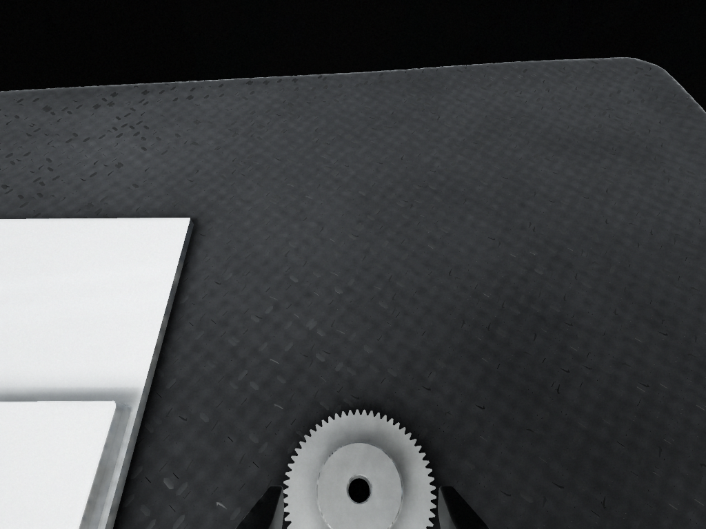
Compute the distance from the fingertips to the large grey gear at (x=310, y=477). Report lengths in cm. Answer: 4.4 centimetres
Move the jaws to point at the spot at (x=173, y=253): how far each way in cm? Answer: left 10.7 centimetres, then up 5.7 centimetres
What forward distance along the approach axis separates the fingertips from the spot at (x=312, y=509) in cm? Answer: 2.5 centimetres
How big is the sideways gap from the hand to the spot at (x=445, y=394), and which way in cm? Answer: right 4.3 centimetres
